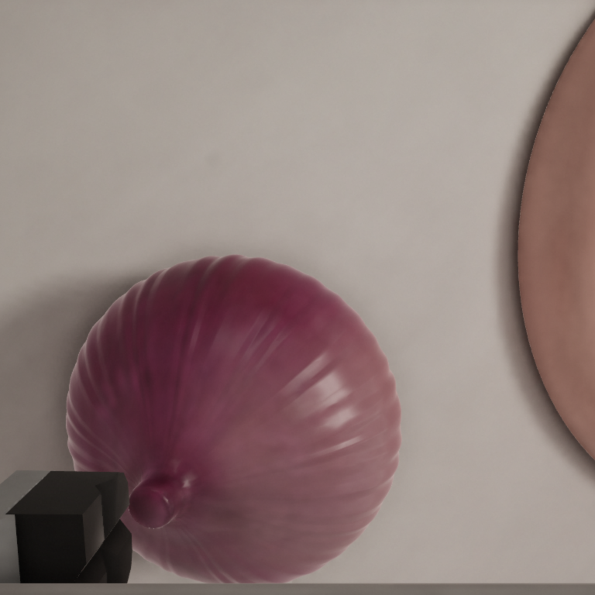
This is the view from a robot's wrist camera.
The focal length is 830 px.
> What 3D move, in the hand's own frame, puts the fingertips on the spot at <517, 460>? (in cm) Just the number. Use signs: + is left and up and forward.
(-3.8, -4.1, 12.6)
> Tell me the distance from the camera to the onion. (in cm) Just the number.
16.3
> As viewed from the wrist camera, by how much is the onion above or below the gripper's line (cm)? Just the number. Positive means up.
1.1
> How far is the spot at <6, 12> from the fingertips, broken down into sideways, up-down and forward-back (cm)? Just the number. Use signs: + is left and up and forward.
(8.9, 8.4, 8.5)
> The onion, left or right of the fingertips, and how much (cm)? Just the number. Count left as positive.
2.5
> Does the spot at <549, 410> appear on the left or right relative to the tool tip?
right
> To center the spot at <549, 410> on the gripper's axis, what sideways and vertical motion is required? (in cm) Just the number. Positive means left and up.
(-4.7, -2.6)
